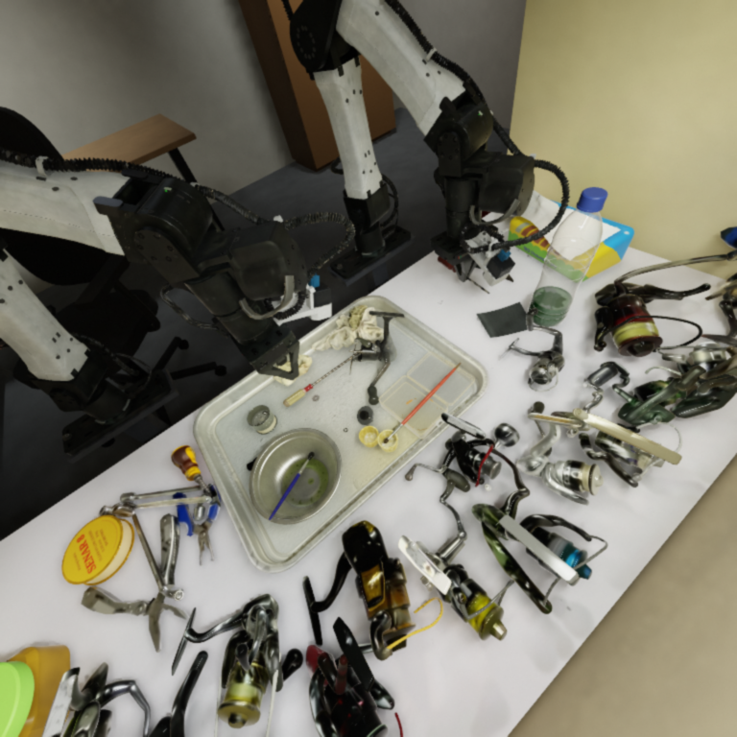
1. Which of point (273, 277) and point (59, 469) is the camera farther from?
Probably point (59, 469).
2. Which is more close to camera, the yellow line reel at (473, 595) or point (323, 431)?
the yellow line reel at (473, 595)
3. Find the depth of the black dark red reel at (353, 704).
That's 12.4 inches.
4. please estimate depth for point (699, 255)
Maybe 23.1 inches.
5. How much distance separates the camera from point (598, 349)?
I'd estimate 19.7 inches.
